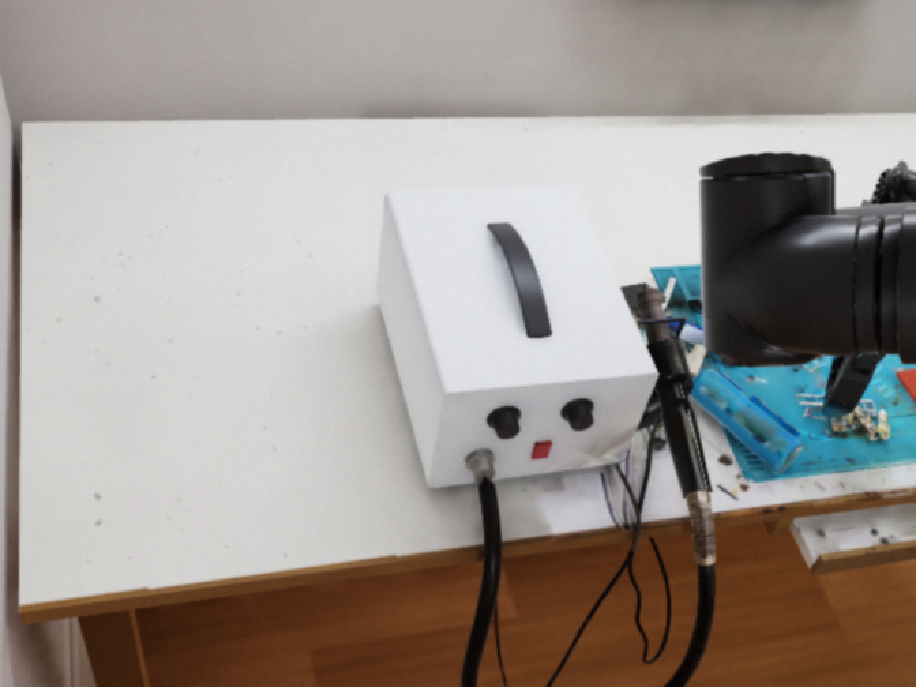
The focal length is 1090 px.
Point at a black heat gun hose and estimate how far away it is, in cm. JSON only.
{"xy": [699, 524], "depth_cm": 92.4}
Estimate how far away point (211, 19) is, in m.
1.15
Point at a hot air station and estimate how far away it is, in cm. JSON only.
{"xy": [475, 356], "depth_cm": 89.1}
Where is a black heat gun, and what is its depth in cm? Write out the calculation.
Location: (686, 453)
Endpoints: (661, 323), (695, 502)
Apparent size = sqrt((695 - 661)^2 + (502 - 323)^2) = 182 px
Actual size ≈ 16.2 cm
Distance from the camera = focal length * actual size / apparent size = 1090 * 16.2 / 182 = 97.0 cm
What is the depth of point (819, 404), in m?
1.12
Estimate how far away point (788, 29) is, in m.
1.37
